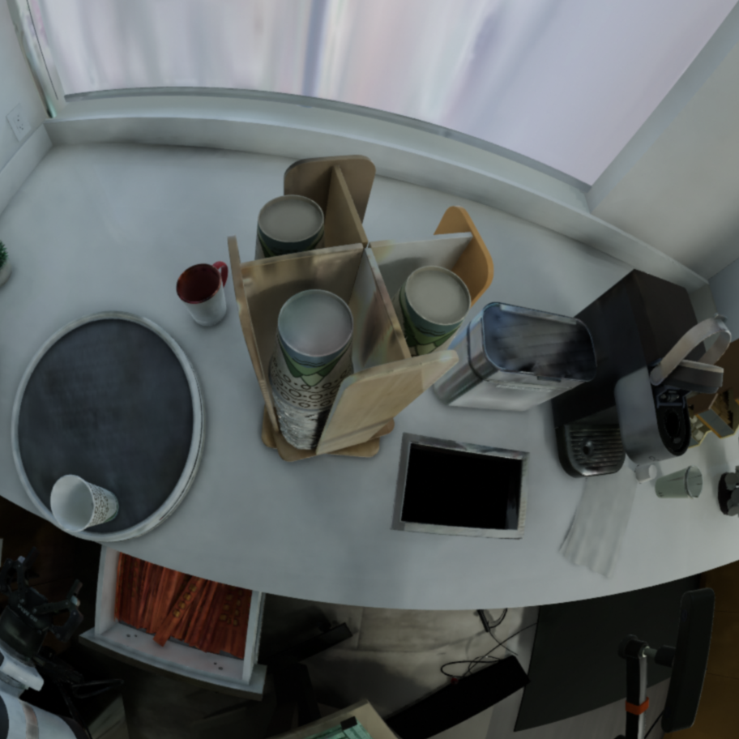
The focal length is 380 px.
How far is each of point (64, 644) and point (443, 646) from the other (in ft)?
5.292

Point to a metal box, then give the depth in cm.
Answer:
(523, 353), 57.2 cm

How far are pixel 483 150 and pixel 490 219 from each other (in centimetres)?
21.7

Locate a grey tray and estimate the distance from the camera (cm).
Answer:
[150, 429], 60.5 cm

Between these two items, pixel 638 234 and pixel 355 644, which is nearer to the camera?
pixel 638 234

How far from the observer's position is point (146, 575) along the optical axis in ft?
2.049

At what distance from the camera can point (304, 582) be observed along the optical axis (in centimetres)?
59.1

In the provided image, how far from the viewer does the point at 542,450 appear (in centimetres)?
75.9

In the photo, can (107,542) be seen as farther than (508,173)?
No

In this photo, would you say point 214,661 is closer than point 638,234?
Yes

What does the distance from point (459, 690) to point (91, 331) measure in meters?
1.878

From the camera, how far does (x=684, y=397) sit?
0.530 m

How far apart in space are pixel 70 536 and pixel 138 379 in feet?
3.456

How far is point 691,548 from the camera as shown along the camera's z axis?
0.739 meters

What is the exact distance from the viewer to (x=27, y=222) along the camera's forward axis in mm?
709

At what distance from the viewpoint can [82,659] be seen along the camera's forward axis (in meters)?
0.965

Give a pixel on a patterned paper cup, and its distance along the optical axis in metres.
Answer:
(79, 500), 0.492 metres

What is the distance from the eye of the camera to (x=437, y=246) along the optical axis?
316mm

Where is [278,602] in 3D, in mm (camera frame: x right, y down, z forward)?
(-367, 929, 1275)

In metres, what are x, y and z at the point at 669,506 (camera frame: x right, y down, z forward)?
(0.840, 0.393, 0.772)

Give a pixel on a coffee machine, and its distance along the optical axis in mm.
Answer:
(628, 348), 573 mm
